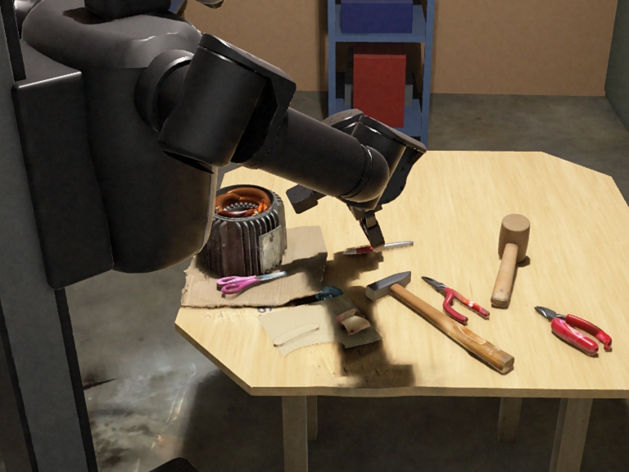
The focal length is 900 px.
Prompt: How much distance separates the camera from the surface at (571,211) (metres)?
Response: Around 1.92m

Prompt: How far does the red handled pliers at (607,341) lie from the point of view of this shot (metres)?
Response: Around 1.48m

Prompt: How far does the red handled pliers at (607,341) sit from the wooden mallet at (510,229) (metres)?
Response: Around 0.31m

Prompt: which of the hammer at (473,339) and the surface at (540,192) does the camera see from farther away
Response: The surface at (540,192)

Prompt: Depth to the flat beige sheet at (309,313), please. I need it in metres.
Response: Around 1.60m

